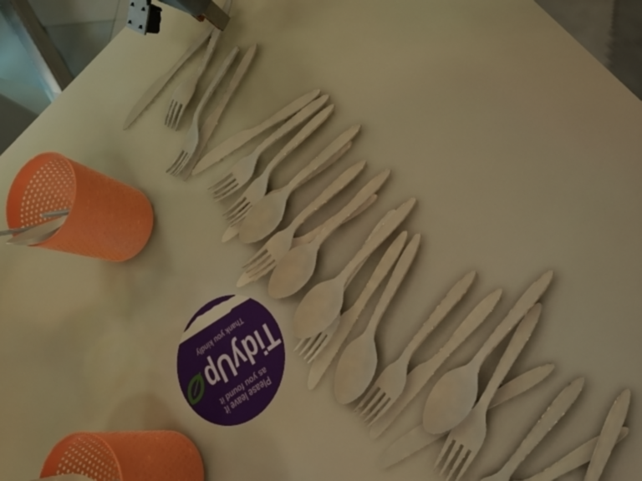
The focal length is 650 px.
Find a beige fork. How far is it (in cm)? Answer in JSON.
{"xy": [189, 88], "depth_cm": 67.4}
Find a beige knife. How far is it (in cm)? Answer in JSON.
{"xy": [348, 317], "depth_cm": 55.0}
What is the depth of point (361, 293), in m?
0.548
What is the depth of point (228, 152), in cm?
64.3
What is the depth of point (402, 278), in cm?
52.9
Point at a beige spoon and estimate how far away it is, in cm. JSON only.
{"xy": [309, 316], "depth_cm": 55.2}
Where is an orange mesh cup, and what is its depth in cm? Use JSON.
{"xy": [184, 460], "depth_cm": 56.2}
